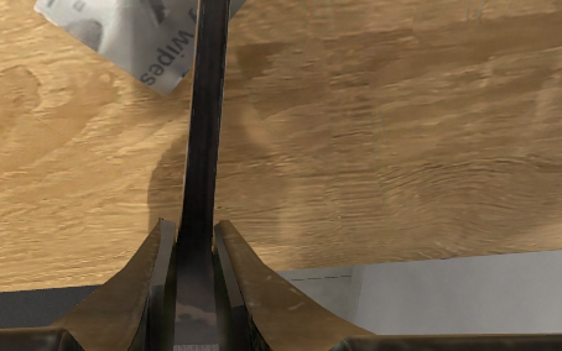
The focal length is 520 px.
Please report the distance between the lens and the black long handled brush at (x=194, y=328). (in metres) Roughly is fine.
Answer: Approximately 0.17 metres.
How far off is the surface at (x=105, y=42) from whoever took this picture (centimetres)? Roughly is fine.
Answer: Approximately 16 centimetres.
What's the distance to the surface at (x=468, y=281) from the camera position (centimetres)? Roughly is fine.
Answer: Approximately 84 centimetres.
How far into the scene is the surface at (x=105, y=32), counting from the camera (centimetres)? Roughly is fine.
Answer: Approximately 16 centimetres.
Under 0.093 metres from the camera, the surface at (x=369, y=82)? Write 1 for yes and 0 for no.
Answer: 0
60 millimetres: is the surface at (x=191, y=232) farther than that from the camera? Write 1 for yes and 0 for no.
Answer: 1
